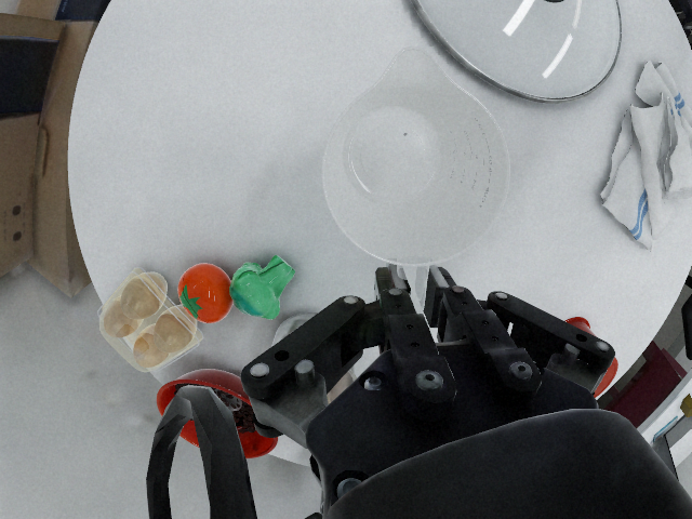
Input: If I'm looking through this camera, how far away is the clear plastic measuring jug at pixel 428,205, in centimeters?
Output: 19.2 cm
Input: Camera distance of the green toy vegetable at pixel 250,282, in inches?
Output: 10.4 in
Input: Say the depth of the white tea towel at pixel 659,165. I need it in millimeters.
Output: 238 mm
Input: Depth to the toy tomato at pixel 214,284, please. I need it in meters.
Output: 0.269 m
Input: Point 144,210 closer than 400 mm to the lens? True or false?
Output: True
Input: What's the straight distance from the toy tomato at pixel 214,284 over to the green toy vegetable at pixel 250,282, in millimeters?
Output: 37 mm
